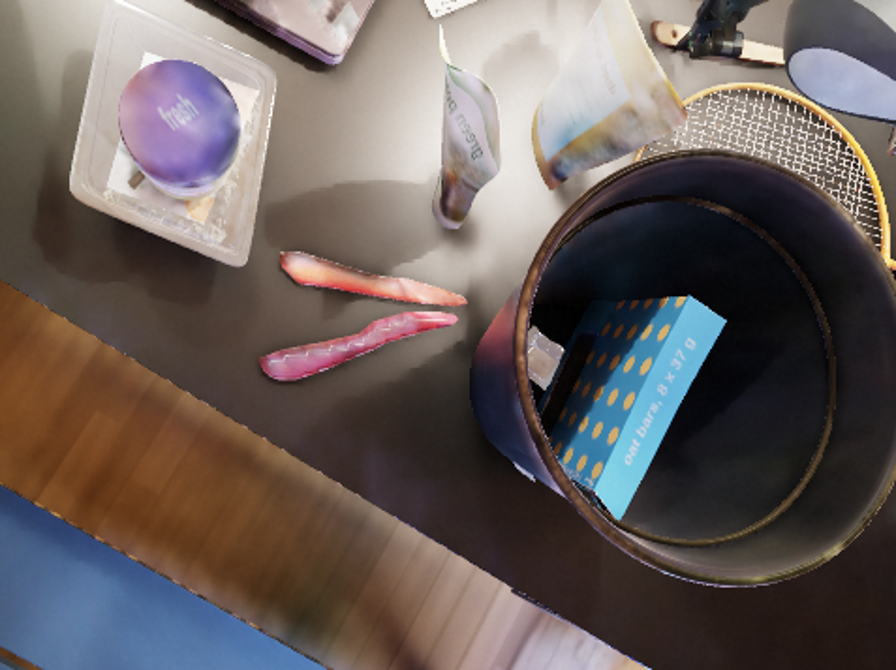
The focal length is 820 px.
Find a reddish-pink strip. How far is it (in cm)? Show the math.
Location: (348, 350)
Endpoints: (266, 371), (450, 314)
Size in the image = sqrt((450 - 266)^2 + (371 - 314)^2) = 193 px
True size ≈ 18.2 cm
Depth = focal length * true size / size in the image = 820 * 18.2 / 193 = 77.3 cm
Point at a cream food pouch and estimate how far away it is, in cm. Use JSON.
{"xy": [620, 79], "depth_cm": 67.2}
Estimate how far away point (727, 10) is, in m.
0.709
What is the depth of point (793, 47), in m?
0.542
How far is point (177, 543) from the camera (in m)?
1.431
